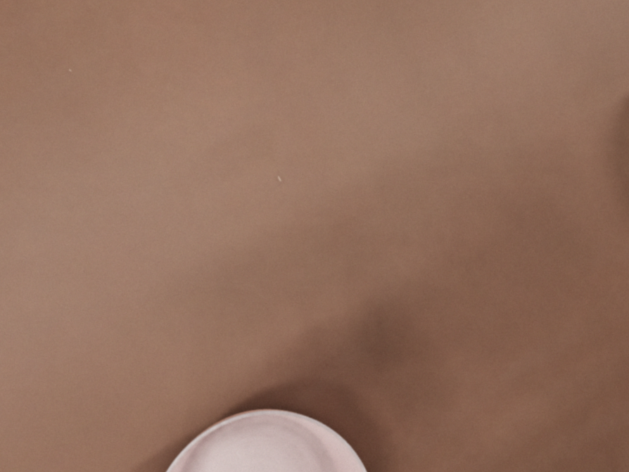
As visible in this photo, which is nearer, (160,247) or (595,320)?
(160,247)

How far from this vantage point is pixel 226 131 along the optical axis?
0.35m

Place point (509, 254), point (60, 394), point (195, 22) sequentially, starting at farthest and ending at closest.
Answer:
point (509, 254) → point (195, 22) → point (60, 394)

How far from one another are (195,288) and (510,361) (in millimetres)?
210

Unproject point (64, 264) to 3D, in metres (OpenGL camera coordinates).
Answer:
(-0.144, -0.017, -0.326)

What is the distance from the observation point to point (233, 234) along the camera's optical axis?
345 millimetres

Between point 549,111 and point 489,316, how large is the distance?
0.15 m

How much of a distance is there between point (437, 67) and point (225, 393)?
0.25 metres

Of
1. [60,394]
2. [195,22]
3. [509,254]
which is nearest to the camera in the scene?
[60,394]

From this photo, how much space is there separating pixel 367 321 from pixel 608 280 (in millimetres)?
174

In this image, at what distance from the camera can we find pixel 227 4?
1.152 ft

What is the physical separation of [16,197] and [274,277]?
155 mm

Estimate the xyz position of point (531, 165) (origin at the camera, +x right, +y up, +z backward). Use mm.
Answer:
(146, 47, -385)

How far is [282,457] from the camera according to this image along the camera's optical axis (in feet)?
1.12

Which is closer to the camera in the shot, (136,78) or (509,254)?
(136,78)

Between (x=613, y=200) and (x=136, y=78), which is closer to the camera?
(x=136, y=78)

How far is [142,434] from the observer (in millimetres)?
330

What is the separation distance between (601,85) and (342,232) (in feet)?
0.70

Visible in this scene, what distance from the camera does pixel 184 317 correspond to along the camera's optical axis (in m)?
0.34

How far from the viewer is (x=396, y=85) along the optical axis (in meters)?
0.37

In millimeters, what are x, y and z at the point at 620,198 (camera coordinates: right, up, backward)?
(212, 26, -397)

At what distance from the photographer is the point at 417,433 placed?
1.186 ft

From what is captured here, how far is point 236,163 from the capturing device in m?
0.35
